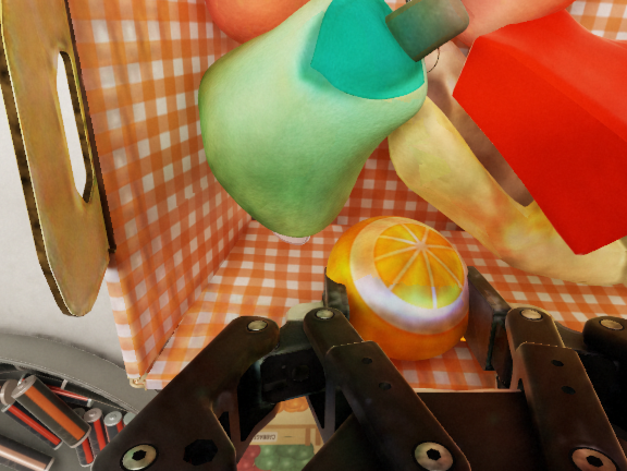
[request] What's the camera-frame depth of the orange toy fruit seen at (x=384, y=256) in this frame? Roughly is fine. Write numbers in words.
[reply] fifteen centimetres
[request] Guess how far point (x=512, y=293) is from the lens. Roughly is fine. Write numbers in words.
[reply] nineteen centimetres
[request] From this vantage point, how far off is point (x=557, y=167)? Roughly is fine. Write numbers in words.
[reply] thirteen centimetres
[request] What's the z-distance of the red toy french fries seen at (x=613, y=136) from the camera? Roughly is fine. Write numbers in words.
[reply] eleven centimetres
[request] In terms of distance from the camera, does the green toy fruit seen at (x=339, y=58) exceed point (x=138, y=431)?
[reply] yes
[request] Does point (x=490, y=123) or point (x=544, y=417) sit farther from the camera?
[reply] point (x=490, y=123)
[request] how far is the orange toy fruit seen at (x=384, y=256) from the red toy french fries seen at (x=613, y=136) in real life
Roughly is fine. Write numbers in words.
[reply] seven centimetres
